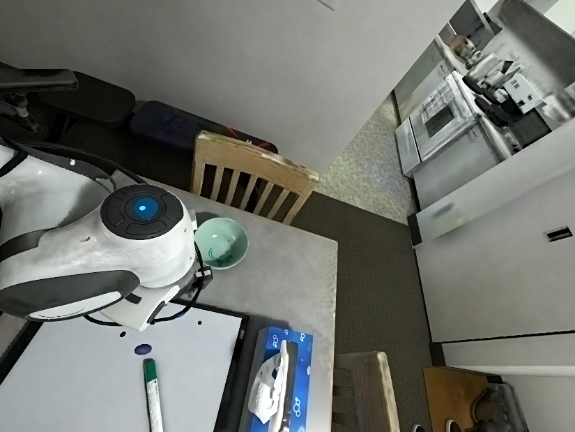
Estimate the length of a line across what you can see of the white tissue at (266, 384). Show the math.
True size ≈ 6.1 cm
Opposite edges: (254, 380), (280, 390)
Size in the image = √((280 - 254)² + (390 - 380)²) = 28 px
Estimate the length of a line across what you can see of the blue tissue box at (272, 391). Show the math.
True size ≈ 14.6 cm
Opposite edges: (246, 389), (307, 394)
Size in the image = √((307 - 246)² + (394 - 389)²) = 61 px
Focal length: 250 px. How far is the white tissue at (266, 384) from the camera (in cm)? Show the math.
Depth = focal length × true size / size in the image = 250 × 6.1 / 28 = 54.5 cm
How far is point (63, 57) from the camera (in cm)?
136.4
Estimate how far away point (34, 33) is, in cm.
127.4
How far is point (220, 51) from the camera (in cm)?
125.4
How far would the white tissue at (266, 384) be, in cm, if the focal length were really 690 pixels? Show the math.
Depth = focal length × true size / size in the image = 690 × 6.1 / 28 = 150.3 cm
